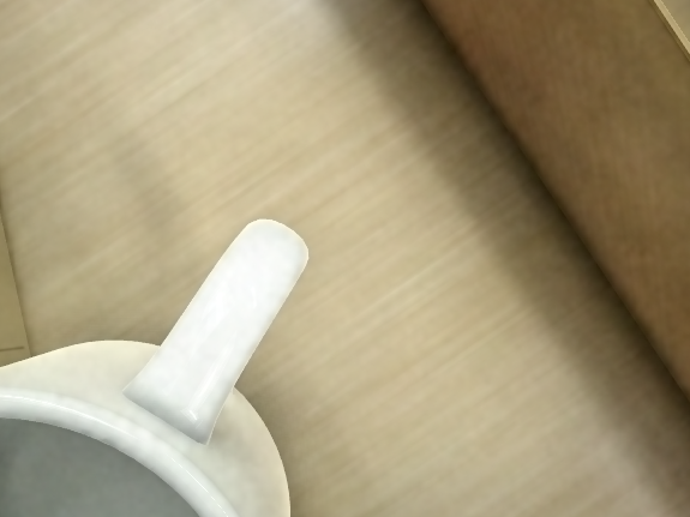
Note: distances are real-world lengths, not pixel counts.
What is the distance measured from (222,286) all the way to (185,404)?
0.018 m

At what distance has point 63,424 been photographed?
9.8 centimetres

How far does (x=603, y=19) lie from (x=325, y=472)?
118mm

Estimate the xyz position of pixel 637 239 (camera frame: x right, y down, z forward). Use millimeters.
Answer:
(60, -4, 168)

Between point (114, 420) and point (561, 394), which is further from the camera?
point (561, 394)

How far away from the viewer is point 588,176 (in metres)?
0.171

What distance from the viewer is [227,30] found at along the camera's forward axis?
0.629 feet

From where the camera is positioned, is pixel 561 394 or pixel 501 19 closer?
pixel 501 19

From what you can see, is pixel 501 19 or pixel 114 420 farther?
pixel 501 19

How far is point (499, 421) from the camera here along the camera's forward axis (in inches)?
7.67

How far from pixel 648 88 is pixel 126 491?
137 mm

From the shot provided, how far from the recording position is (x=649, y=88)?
12.9 centimetres

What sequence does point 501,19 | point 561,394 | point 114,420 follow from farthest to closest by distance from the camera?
point 561,394, point 501,19, point 114,420

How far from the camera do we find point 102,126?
7.44 inches

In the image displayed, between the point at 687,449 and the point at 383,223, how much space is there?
9.2cm

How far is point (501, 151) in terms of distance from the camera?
0.196 meters

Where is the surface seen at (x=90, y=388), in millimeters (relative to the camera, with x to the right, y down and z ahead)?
(-35, 18, 109)

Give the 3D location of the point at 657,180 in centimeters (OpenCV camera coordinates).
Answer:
(5.5, -1.4, 14.5)

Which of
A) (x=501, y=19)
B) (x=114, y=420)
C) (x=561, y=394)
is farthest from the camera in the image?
(x=561, y=394)

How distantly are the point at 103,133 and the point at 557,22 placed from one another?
106mm

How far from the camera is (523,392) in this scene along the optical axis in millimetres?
195

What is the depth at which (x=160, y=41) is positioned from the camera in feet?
0.625

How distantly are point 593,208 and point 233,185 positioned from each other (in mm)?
82
